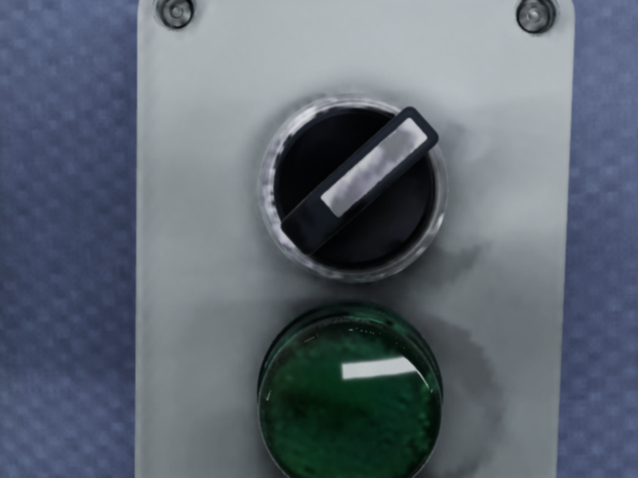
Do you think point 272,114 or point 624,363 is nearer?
point 272,114

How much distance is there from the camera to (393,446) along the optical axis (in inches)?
3.95

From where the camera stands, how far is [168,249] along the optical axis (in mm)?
115

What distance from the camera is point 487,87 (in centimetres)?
11.1

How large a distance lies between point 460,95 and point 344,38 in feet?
0.07

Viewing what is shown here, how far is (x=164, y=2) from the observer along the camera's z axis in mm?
115

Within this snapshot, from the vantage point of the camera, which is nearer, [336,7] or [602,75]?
[336,7]

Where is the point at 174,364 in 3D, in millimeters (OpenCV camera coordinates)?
(-24, 21, 116)

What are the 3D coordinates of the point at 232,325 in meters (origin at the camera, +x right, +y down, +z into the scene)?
(-0.014, 0.014, 0.115)

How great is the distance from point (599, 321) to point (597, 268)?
14 mm

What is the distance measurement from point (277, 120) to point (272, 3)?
0.02m

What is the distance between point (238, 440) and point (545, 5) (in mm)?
88

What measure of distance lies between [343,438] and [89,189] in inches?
4.29

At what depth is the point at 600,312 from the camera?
0.17m

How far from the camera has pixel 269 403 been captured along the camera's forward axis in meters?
0.10

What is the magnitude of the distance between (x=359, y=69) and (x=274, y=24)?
16 mm

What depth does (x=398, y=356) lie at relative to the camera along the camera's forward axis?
0.10 meters

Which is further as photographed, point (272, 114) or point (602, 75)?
point (602, 75)

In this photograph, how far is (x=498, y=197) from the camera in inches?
4.40

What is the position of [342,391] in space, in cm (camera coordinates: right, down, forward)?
(0.3, 2.2, 10.0)

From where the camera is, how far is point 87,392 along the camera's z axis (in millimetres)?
182
